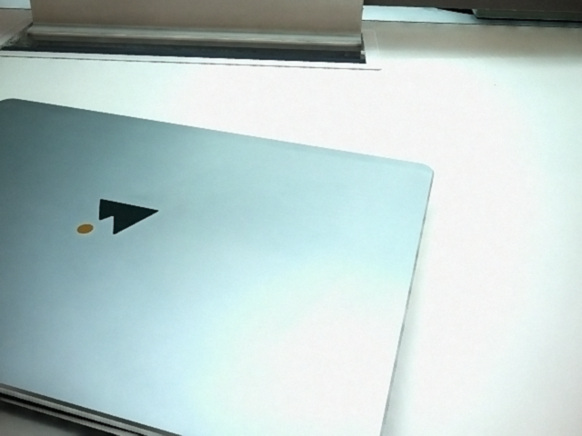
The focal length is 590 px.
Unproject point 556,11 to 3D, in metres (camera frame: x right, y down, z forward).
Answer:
(0.302, -0.235, 0.664)

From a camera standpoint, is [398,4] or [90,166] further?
[398,4]

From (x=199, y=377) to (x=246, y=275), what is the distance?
63mm

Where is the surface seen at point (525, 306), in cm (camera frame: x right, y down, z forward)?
(12.1, 4.6, 30.2)

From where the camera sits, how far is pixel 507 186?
15.62 inches

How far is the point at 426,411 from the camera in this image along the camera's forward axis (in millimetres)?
249

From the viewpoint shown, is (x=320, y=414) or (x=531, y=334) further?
(x=531, y=334)

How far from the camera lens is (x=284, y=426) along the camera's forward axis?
217 millimetres

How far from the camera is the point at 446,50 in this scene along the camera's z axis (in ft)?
2.01

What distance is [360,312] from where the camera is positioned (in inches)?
10.46

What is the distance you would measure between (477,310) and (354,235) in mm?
74

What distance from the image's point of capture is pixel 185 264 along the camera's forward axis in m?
0.29

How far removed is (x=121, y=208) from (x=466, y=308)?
0.19 metres

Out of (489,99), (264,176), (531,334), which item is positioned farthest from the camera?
(489,99)

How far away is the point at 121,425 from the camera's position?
0.22 metres

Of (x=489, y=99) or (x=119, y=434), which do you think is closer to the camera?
(x=119, y=434)

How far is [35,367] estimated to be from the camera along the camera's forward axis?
23.7 centimetres

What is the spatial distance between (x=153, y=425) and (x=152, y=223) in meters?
0.13

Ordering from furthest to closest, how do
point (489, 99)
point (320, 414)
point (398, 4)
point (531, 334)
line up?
point (398, 4), point (489, 99), point (531, 334), point (320, 414)

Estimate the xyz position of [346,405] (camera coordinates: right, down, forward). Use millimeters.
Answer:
(21, 72, 225)

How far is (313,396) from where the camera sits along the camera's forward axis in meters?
0.23

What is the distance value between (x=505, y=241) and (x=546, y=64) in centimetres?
31.9

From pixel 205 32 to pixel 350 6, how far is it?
16.2 cm
